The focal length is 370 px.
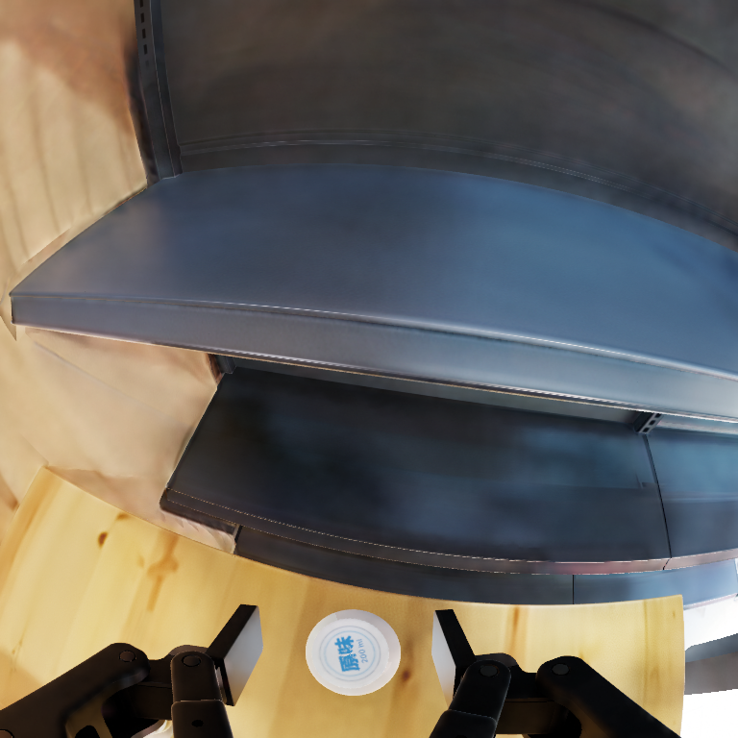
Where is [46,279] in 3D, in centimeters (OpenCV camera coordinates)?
(-29.9, -8.3, 24.1)

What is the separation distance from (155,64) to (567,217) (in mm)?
534

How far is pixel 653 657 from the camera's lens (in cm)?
19.3

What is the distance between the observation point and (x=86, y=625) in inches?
8.52

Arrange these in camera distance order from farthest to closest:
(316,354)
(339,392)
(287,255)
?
(339,392) > (287,255) > (316,354)

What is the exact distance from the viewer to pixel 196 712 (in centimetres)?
4.5

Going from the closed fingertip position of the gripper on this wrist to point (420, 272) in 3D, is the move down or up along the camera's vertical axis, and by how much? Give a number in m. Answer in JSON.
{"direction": "up", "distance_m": 0.157}

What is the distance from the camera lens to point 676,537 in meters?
0.450

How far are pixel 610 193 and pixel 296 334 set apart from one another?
0.426 m

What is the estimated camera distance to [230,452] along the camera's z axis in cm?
60.1

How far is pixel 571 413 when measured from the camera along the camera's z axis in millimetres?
649

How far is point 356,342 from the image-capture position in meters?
0.194

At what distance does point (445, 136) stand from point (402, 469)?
1.605ft

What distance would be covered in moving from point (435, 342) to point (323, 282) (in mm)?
74

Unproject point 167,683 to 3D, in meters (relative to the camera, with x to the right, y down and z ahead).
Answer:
(-0.053, 0.083, 0.060)

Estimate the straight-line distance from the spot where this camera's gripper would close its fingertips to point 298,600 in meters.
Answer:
0.186

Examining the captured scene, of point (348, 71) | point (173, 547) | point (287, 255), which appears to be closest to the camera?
point (287, 255)

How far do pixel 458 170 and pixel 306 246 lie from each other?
26.1 centimetres

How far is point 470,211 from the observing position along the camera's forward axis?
0.965ft

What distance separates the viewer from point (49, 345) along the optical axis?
0.300 m

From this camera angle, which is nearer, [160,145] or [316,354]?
[316,354]

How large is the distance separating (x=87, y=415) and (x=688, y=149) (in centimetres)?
83.2

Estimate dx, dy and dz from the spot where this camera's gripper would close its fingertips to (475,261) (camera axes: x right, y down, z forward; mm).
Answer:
(79, -169, 112)

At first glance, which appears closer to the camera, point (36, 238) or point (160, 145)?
point (36, 238)

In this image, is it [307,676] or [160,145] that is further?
[160,145]

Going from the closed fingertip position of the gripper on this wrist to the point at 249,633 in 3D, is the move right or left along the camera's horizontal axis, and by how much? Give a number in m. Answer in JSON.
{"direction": "left", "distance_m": 0.033}

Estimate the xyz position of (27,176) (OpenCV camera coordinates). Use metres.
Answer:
(-0.338, -0.191, 0.213)
